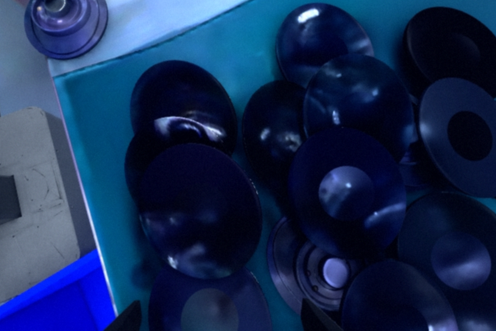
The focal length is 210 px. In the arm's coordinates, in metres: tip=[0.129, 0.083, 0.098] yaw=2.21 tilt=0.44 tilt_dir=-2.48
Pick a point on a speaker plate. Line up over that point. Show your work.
Speaker plate: pixel (462, 115)
Where the gripper would land: (220, 303)
Offset right in the image ≈ 0.159 m
Offset up in the image ≈ 0.113 m
Image right, in the arm's axes = (cos(yaw), sin(yaw)) = (cos(2.21), sin(2.21)) = (-0.597, 0.803)
Image up, in the arm's axes = (-sin(yaw), cos(yaw)) = (-0.803, -0.597)
Move = offset right × image right + offset up × image up = 0.159 × (-0.597, 0.803) + 0.113 × (-0.803, -0.597) = (-0.186, 0.060) m
New position = tip + move = (0.129, 0.083) + (-0.186, 0.060) = (-0.057, 0.143) m
Length of the move = √((-0.186)² + 0.060²) = 0.195 m
Lined up to begin with (within 0.02 m)? 0.195 ≥ 0.02, so no
